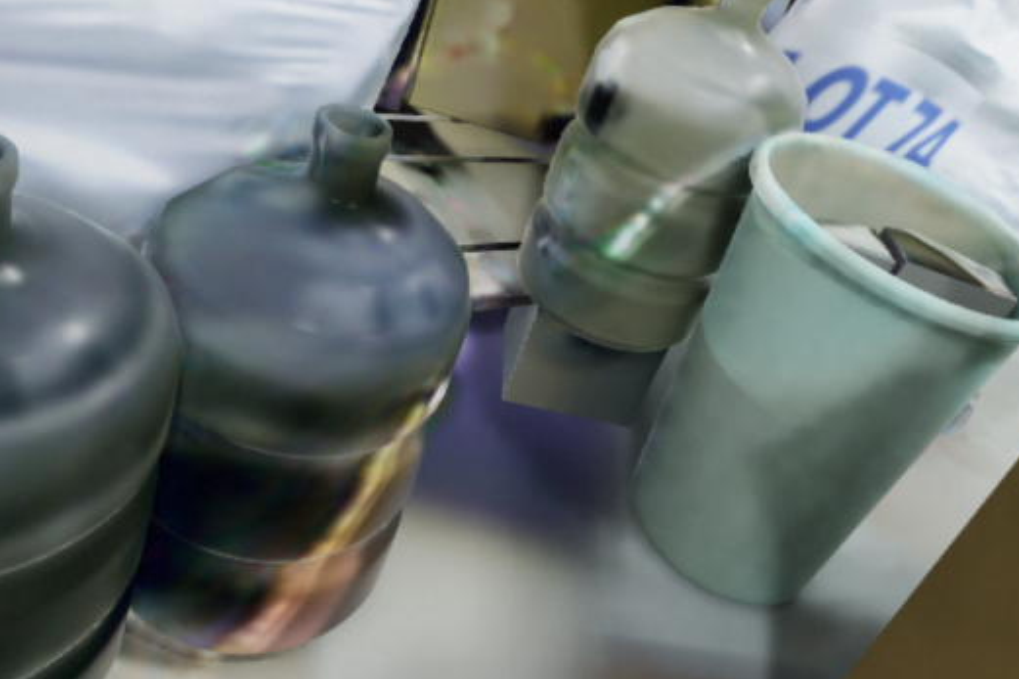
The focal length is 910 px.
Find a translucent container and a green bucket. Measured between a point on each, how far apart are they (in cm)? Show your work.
Translucent container: at (656, 239), depth ≈ 107.1 cm
Green bucket: at (830, 339), depth ≈ 89.7 cm
Offset in the image plane ≈ 19.5 cm
Depth offset = 107.1 - 89.7 = 17.4 cm
Straight-line distance = √(offset in the image plane² + depth offset²) = √(19.5² + 17.4²) = 26.1 cm
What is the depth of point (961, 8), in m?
1.152
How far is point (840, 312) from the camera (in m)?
0.882
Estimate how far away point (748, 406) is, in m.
0.977
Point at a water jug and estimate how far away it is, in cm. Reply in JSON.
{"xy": [341, 345], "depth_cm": 66.8}
